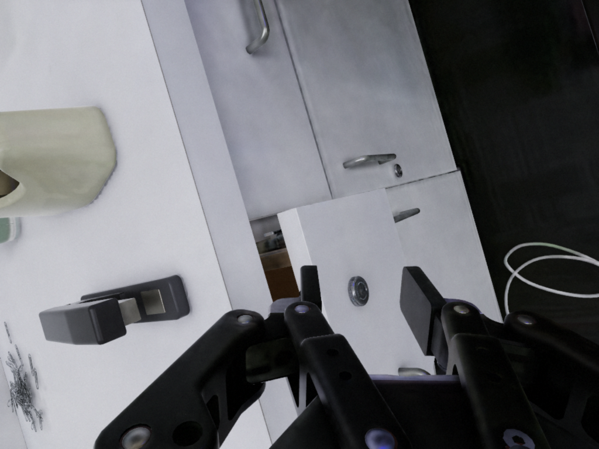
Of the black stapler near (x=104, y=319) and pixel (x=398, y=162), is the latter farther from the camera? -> Yes.
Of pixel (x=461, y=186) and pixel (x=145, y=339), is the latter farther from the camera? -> No.
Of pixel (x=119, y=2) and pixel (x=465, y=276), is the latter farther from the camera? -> Yes.
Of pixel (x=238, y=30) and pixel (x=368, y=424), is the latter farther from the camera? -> No.
